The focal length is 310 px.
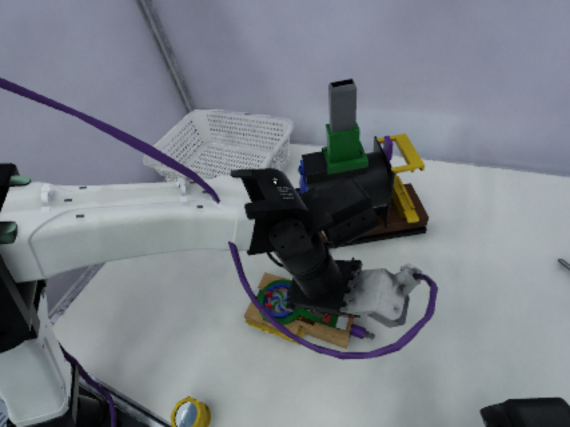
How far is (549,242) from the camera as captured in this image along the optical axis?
0.580m

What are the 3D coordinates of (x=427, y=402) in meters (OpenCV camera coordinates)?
(0.208, 0.276, 0.451)

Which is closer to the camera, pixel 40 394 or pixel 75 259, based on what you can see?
pixel 75 259

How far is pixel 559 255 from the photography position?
0.561 m

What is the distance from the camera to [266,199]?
0.919 feet

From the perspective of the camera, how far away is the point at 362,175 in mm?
534

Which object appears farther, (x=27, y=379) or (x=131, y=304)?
(x=131, y=304)

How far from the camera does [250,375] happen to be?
0.511 m

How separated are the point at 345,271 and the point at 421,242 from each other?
286 millimetres

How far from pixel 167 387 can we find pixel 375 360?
0.353m

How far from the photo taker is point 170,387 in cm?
51.9

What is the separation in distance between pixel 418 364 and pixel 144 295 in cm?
53.7

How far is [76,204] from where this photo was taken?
0.733 feet

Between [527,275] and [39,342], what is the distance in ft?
2.329

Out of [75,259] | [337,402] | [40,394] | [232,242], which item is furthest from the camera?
[337,402]

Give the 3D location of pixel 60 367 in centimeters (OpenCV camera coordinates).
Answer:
(-26.0, 17.9, 35.0)

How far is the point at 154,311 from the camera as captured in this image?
61.8cm
